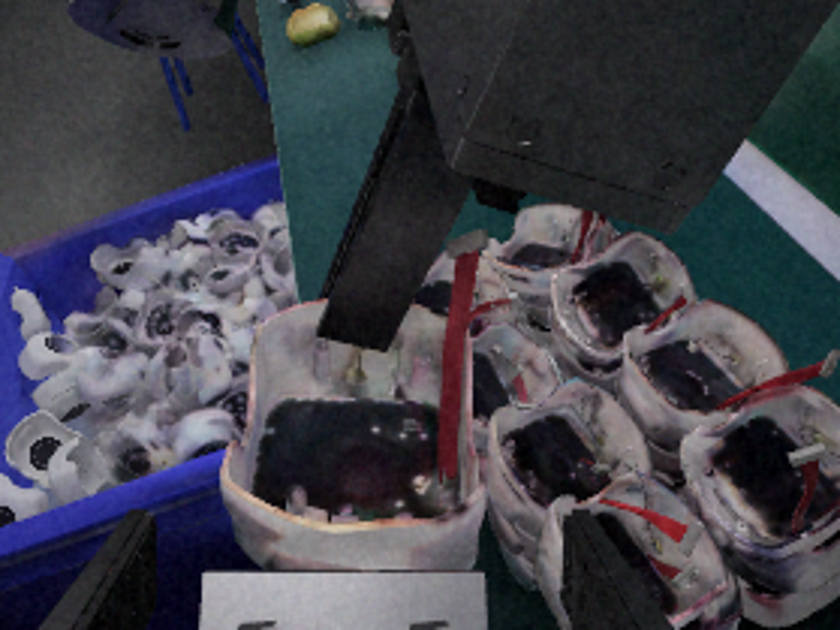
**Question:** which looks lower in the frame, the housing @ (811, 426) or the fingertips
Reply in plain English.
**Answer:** The fingertips are lower in the frame.

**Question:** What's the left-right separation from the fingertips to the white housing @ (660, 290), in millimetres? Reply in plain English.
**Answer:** 196 mm right.

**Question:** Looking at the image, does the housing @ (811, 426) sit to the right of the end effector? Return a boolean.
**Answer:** True

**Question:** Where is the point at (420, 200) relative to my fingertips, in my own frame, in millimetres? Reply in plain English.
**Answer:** 16 mm right, 82 mm up and 36 mm forward in the hand's frame.

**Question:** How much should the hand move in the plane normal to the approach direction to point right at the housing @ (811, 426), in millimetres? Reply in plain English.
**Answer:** To line the gripper up with the housing @ (811, 426) in its own frame, it should move 235 mm right and 50 mm down.

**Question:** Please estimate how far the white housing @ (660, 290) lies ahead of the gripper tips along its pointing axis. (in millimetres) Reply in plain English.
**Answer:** Around 332 mm to go.

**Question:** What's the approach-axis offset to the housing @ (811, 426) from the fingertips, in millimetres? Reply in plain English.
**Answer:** Looks like 219 mm.

